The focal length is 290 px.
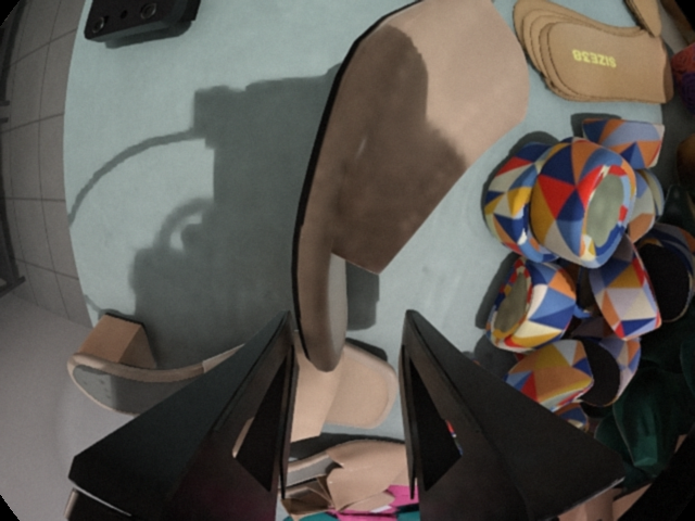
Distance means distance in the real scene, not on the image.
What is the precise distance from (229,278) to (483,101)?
0.158 m

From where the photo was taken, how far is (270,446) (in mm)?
72

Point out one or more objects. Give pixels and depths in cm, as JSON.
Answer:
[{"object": "beige heeled mule", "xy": [447, 91], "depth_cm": 5.4}]

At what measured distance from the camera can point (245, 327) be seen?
17.9cm

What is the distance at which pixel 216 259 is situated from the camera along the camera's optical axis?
0.160 meters

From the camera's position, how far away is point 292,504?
264 millimetres

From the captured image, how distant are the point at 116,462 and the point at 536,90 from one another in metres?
0.214

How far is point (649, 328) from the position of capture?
92 millimetres

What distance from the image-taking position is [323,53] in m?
0.117

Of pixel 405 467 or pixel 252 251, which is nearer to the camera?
pixel 252 251

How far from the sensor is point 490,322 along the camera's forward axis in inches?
6.66

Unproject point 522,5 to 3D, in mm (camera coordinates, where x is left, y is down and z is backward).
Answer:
(-101, -147, -97)

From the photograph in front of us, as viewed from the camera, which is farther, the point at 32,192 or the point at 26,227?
the point at 26,227

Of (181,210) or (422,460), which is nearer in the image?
(422,460)

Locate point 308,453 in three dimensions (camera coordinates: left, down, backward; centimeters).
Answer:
(3.8, 19.1, -24.1)

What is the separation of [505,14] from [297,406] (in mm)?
252

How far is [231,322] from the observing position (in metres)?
0.178

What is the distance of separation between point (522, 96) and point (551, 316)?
0.405ft
